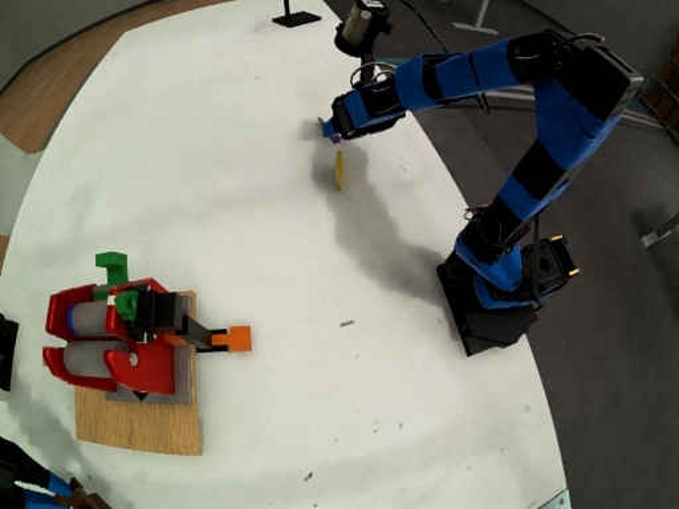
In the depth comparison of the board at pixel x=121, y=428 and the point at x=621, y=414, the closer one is the board at pixel x=121, y=428.
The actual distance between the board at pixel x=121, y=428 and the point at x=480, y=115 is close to two hundred twelve centimetres.
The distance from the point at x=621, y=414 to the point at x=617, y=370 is twenty-two centimetres.
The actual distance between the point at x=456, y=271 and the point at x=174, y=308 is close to twenty-three centimetres.
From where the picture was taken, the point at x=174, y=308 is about eighteen centimetres away.
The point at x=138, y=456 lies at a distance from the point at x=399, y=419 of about twenty-six centimetres.
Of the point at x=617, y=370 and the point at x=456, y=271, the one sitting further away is the point at x=617, y=370.
